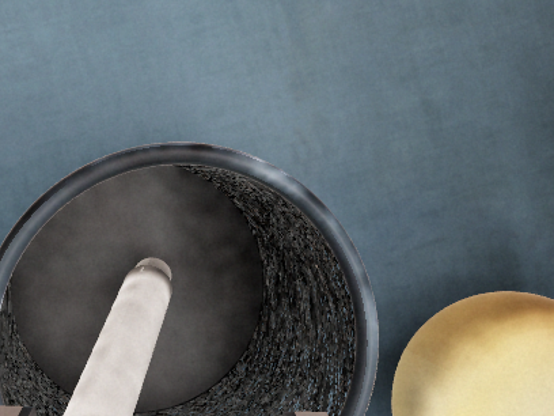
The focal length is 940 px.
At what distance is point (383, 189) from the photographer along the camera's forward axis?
0.985 feet

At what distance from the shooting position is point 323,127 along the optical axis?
0.967 ft

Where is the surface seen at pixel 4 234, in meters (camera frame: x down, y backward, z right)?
(0.008, -0.273, -0.081)

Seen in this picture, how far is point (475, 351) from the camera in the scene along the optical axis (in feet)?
0.836

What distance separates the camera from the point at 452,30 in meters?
0.303

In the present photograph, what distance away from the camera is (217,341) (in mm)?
288

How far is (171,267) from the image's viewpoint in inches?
11.16

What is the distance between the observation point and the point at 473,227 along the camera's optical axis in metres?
0.308

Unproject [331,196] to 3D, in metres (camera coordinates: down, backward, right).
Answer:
(-0.004, -0.297, 0.017)

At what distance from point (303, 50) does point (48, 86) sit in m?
0.079

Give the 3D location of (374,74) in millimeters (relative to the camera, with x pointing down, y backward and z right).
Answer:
(-41, -298, 29)

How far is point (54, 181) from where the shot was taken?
0.276 metres

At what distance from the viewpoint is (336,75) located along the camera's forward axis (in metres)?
0.295

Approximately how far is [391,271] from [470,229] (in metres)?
0.029
